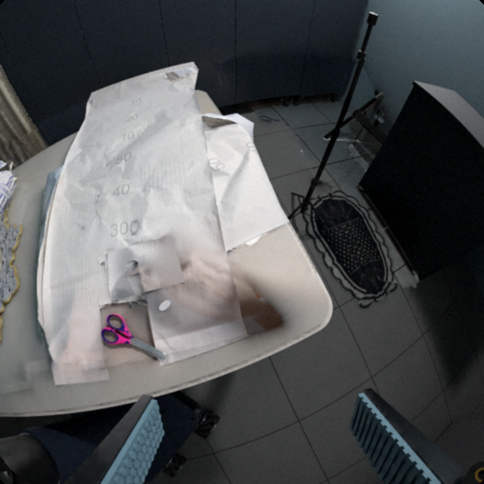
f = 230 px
Of the pink handled scissors at (123, 339) and pixel (87, 268), the fingertips are closer to the pink handled scissors at (123, 339).
The paper offcut at (159, 264) lies roughly 349 mm from the fingertips.
Compared with the jaws, pixel (174, 294) is off to the left.
The remaining forward travel before the fingers are even with pixel (174, 294) is 290 mm.
Projected onto the approach axis, the distance from the fingertips to pixel (105, 373) comes to 225 mm.
Laterally, pixel (105, 373) lies away from the gripper tips by 246 mm left.
